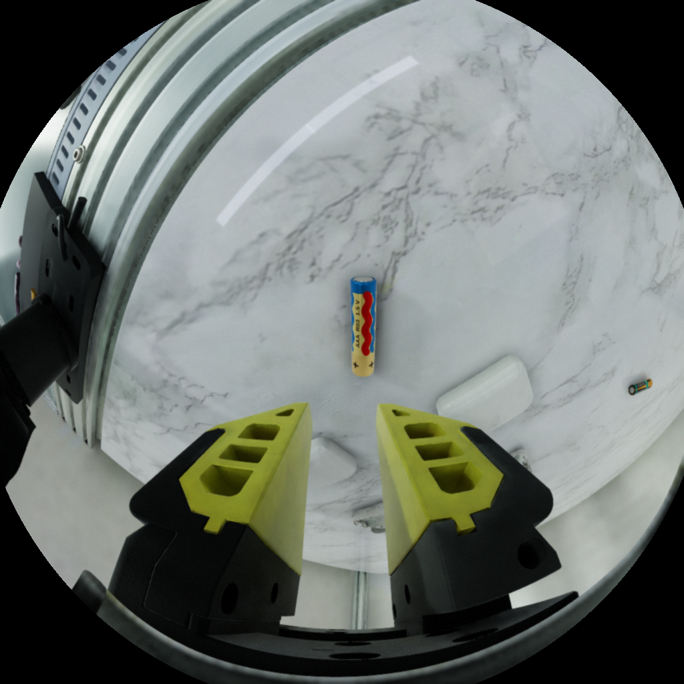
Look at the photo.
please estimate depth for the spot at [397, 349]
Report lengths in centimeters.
11.6 cm.

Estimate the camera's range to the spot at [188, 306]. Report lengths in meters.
0.111 m.

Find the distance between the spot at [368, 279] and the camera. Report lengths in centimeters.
9.3 cm.

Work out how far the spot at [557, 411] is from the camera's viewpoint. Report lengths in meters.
0.135 m.

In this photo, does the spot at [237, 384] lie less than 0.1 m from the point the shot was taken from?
No.

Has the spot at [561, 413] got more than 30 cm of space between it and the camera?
No.

